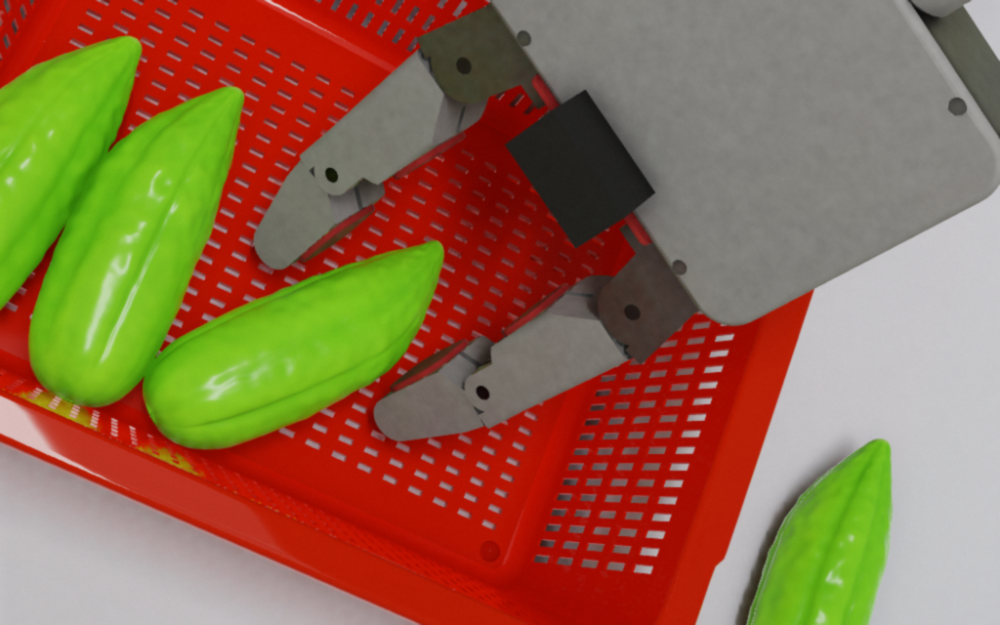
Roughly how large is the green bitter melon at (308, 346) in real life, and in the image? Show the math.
Actual size ~ 12.0 cm
Edge pixels: (148, 413), (433, 296)
Size in pixels = sqrt((433 - 148)**2 + (413 - 296)**2) = 308 px
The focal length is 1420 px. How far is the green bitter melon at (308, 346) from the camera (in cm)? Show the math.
Depth = focal length * actual size / size in pixels = 1420 * 12.0 / 308 = 55.3 cm
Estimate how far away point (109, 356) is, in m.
0.512
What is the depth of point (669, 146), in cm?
44.8
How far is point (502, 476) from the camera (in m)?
0.610
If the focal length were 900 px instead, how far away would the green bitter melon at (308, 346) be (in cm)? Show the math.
Depth = focal length * actual size / size in pixels = 900 * 12.0 / 308 = 35.1 cm
